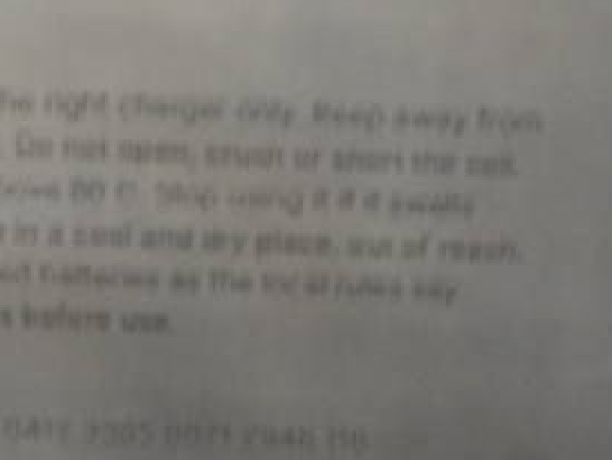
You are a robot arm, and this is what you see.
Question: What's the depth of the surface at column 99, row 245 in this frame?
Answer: 94 mm

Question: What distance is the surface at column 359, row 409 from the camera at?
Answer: 97 mm

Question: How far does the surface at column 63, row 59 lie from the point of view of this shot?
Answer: 91 mm

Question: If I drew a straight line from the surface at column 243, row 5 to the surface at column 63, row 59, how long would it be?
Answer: 10 mm

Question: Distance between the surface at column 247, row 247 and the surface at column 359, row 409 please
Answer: 12 mm

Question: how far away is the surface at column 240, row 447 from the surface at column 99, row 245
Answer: 15 mm

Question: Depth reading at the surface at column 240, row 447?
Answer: 97 mm

